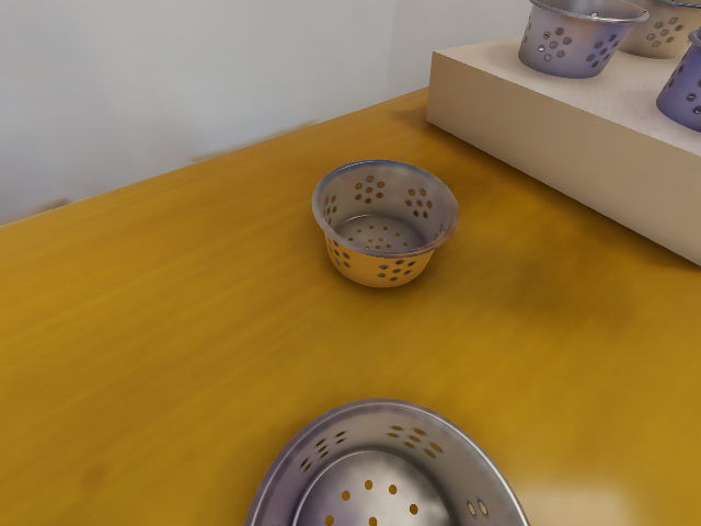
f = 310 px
the depth at the spot at (x=312, y=454)? Tell me briefly.
I'd say 101 mm.
Depth order question: does the spot at (x=297, y=517) come after the spot at (x=526, y=116) going away from the camera? (yes/no)
No.
The spot at (x=685, y=73) is how far from the camera? Tell me briefly.
I'd estimate 176 mm.
The spot at (x=494, y=121) nearer to the lens than the spot at (x=503, y=490)? (yes/no)
No.
